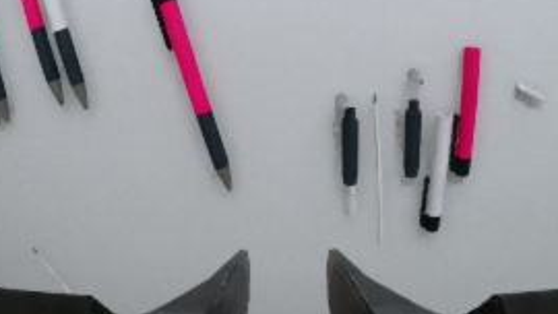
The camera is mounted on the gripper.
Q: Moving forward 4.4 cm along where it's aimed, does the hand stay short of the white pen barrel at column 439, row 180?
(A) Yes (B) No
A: (A) Yes
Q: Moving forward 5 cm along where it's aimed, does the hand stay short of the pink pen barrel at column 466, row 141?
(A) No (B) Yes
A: (B) Yes
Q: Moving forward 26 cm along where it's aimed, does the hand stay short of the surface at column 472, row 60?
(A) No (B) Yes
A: (A) No
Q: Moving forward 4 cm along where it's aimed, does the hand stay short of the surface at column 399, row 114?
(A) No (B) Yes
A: (B) Yes
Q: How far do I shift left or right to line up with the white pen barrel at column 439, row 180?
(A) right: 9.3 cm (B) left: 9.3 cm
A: (A) right: 9.3 cm
